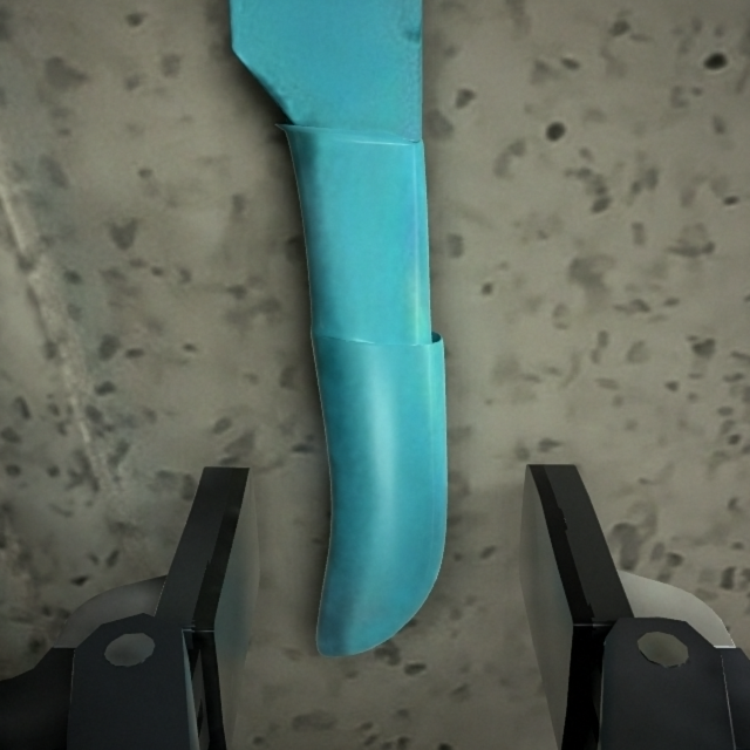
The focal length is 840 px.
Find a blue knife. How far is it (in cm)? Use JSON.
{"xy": [374, 298], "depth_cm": 13.4}
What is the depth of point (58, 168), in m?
0.142
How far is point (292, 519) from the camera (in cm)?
15.8
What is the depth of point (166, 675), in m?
0.084
